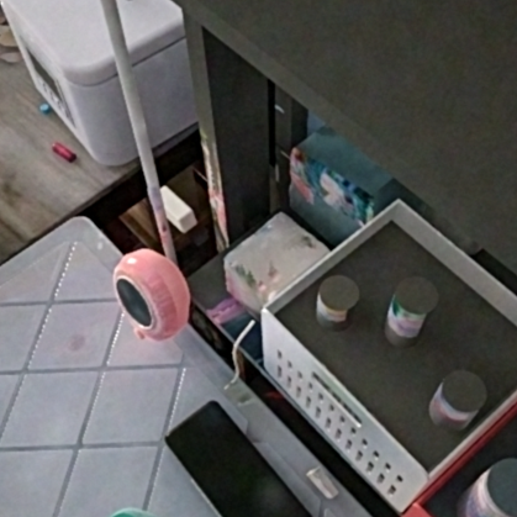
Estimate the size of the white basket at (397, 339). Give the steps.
Real size ≈ 25.8 cm
Edges: (323, 259), (487, 429)
Size in pixels = √((487 − 323)² + (429 − 259)²) = 236 px
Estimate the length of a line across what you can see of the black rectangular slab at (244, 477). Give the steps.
Real size ≈ 8.6 cm
Edges: (209, 505), (266, 461)
Size in pixels = √((266 − 209)² + (505 − 461)²) = 72 px
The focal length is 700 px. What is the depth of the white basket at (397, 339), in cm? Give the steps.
Distance from the camera = focal length × real size / size in pixels = 700 × 25.8 / 236 = 76.5 cm
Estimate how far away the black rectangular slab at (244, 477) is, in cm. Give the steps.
Distance from the camera = focal length × real size / size in pixels = 700 × 8.6 / 72 = 83.6 cm
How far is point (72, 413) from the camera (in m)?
0.95
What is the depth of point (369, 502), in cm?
133.5
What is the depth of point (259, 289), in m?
0.83
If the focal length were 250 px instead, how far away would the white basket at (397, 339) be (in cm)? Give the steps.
Distance from the camera = focal length × real size / size in pixels = 250 × 25.8 / 236 = 27.3 cm
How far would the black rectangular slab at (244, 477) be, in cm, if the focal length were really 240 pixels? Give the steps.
Distance from the camera = focal length × real size / size in pixels = 240 × 8.6 / 72 = 28.7 cm
